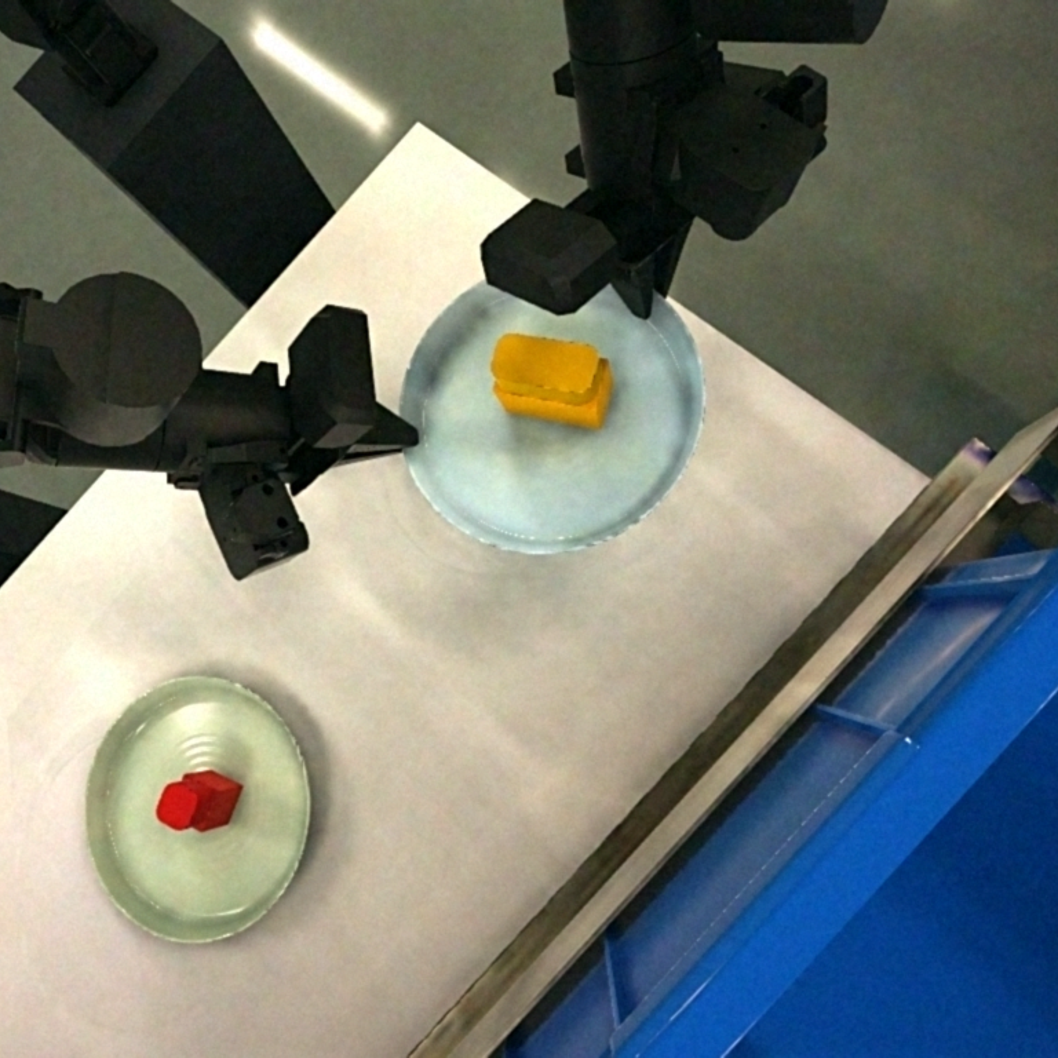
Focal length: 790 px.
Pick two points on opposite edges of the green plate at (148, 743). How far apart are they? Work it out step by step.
Real size ≈ 18.3 cm
Edges: (196, 676), (196, 943)
Size in the image = 943 - 676 = 267 px
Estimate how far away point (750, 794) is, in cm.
34.3
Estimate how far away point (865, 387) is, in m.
1.25
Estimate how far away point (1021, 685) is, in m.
0.22
